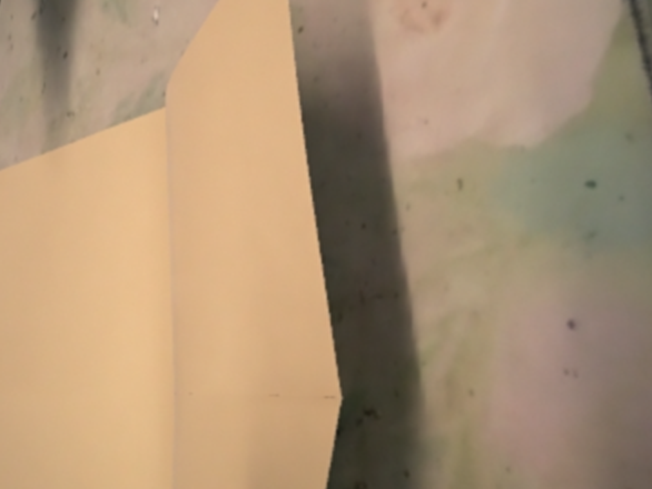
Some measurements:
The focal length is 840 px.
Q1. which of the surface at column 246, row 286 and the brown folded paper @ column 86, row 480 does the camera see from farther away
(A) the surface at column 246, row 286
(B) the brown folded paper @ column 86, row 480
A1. (B)

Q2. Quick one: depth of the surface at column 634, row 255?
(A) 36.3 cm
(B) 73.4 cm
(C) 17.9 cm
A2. (C)

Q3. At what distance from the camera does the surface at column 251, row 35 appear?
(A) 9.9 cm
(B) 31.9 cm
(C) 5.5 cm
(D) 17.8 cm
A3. (D)

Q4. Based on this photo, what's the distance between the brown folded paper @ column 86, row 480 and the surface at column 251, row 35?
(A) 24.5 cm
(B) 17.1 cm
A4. (B)

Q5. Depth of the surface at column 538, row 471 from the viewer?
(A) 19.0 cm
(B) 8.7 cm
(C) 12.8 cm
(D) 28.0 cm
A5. (A)

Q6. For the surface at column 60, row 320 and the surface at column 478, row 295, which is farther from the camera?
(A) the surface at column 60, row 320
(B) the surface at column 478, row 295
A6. (A)

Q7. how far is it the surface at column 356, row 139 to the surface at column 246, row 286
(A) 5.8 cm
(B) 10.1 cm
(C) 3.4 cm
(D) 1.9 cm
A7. (A)

